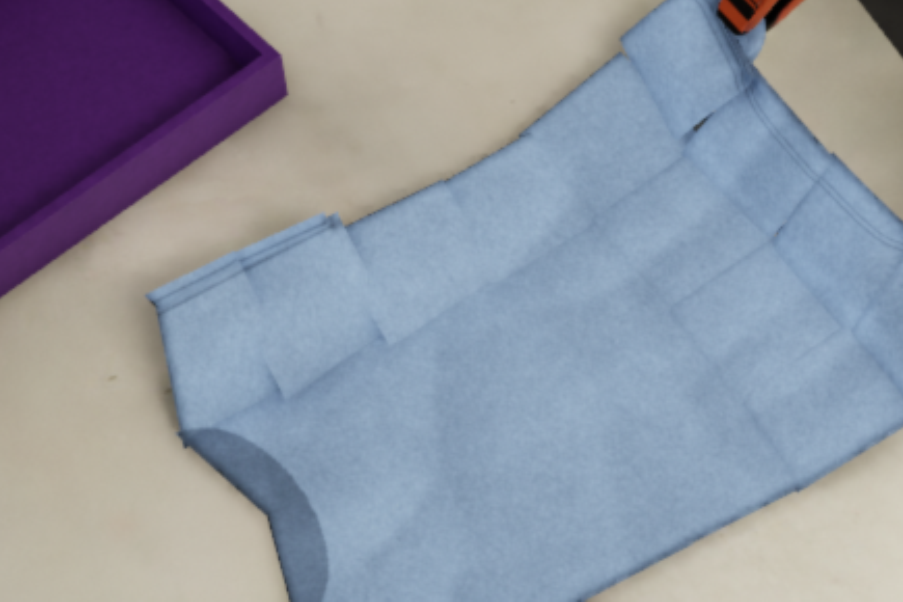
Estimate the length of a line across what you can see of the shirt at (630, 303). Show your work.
Physical span: about 38.8 cm
Edges: (267, 516), (853, 173)
Span in the image = sqrt((853 - 267)^2 + (516 - 173)^2) = 679 px
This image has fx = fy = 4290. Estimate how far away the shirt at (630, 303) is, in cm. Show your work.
Depth = focal length * physical span / span in the image = 4290 * 38.8 / 679 = 245.1 cm
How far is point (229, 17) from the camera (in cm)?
257.8
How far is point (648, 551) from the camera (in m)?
2.38
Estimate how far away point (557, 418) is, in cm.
243.4
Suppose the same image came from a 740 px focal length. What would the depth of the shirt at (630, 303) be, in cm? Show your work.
Depth = focal length * physical span / span in the image = 740 * 38.8 / 679 = 42.3 cm
